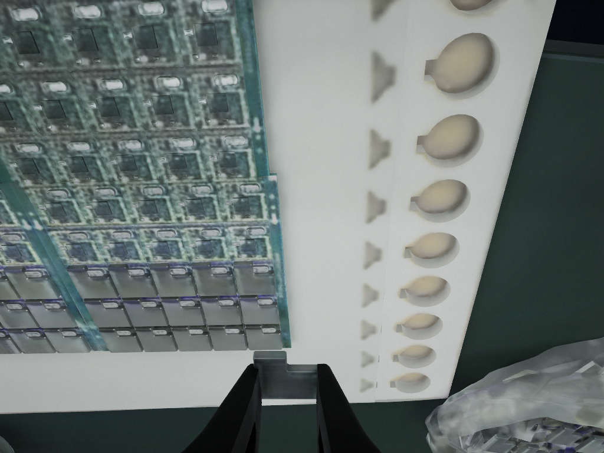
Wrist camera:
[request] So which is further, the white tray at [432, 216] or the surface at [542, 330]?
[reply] The surface at [542, 330]
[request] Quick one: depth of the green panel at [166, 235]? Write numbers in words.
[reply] Seventeen centimetres
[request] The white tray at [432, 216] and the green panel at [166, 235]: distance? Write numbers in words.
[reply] Twelve centimetres
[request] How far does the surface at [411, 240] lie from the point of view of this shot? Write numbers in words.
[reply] Eighteen centimetres
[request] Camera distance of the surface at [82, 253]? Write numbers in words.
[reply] Eighteen centimetres
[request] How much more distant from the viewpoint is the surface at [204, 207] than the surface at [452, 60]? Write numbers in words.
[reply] Two centimetres
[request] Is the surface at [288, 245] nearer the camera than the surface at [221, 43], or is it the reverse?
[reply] The surface at [221, 43]
